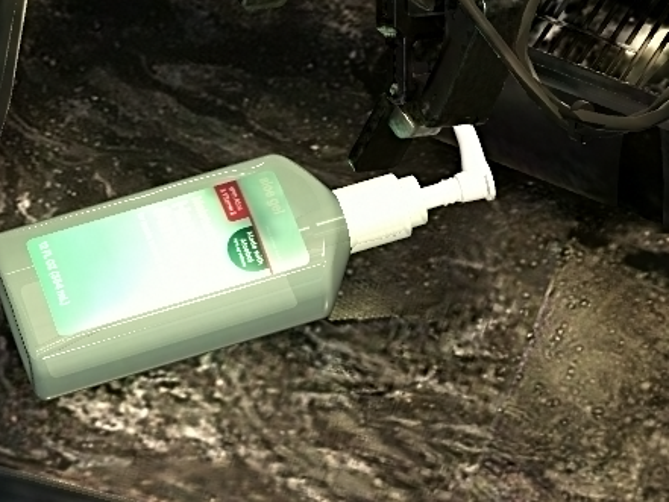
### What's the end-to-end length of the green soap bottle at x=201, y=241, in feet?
0.5 ft

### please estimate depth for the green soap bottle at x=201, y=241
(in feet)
5.0 ft

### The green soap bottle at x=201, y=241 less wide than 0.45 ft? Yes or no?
yes

